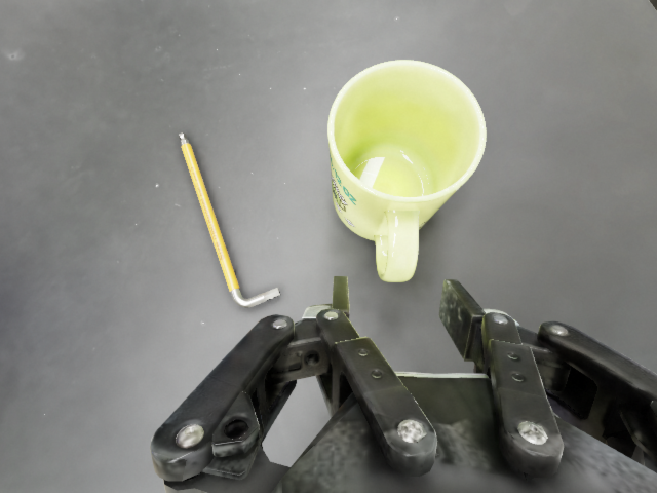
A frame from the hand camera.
please estimate depth for the point at x=210, y=307
[centimetres] Digits only. -> 25.5
Of the two, the point at x=329, y=366 and the yellow green cup at x=434, y=134, which one is farther back? -> yellow green cup at x=434, y=134
Tell me how far it is between the allen key at x=224, y=257 and the point at x=558, y=207. [centimetres] Digits only. -> 27.1
Find the depth of the allen key at x=224, y=257. [centimetres] Digits only. -> 25.5
